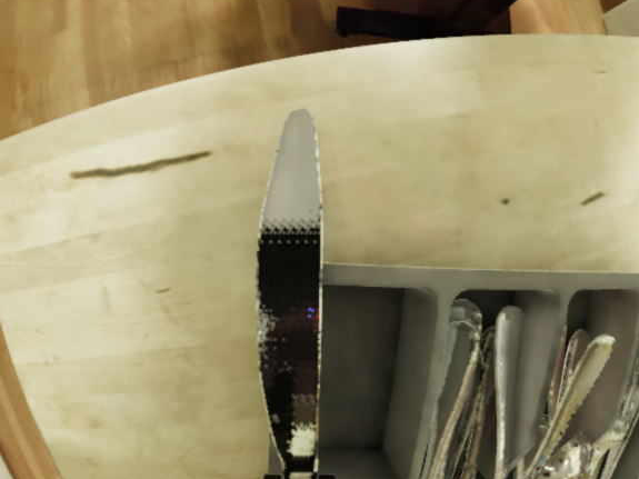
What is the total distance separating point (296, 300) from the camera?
5.27 inches

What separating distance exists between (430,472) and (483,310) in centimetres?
9.8

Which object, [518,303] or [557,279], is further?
[518,303]

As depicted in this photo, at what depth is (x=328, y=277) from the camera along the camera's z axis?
6.27 inches

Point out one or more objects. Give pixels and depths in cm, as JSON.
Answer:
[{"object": "utensil", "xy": [562, 417], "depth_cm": 16.5}, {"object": "silver spoon", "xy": [573, 453], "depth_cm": 17.8}, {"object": "knife", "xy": [293, 408], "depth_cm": 13.6}]

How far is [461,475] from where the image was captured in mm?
210

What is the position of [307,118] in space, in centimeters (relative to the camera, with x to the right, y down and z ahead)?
(-0.4, -4.0, 13.1)

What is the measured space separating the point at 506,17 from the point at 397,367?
3.721ft

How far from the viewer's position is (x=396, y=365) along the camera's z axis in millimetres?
206

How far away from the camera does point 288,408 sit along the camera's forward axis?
0.136m

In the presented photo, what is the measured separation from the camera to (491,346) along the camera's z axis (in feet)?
0.644

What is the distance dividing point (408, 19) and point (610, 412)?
1.032m

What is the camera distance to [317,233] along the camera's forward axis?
5.23 inches

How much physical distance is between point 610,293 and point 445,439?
12.8 cm

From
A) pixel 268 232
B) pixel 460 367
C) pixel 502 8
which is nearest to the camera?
pixel 268 232

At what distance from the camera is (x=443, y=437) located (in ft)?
0.646

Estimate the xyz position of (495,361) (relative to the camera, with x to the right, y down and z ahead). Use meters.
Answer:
(0.091, 0.063, 0.191)

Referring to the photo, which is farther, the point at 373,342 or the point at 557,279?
the point at 373,342
